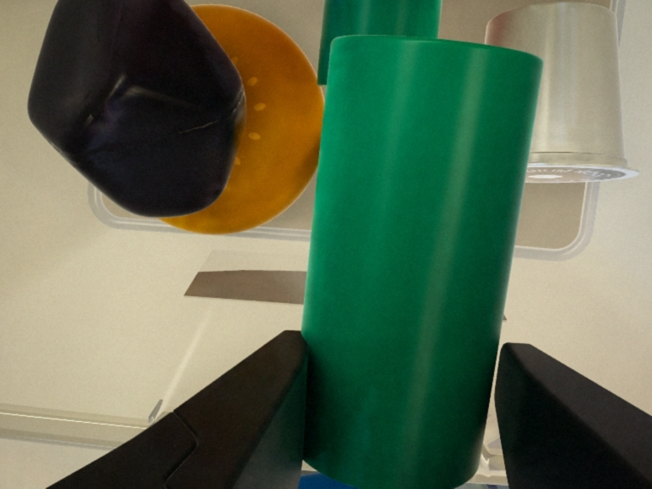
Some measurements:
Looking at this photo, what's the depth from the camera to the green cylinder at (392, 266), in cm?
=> 8.9 cm
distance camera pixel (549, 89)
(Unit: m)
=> 0.188 m
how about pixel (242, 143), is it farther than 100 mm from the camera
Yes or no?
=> Yes
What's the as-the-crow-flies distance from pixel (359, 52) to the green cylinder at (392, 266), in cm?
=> 2.7 cm
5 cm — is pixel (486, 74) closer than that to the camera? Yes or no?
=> No
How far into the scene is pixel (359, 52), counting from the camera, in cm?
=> 8.8 cm
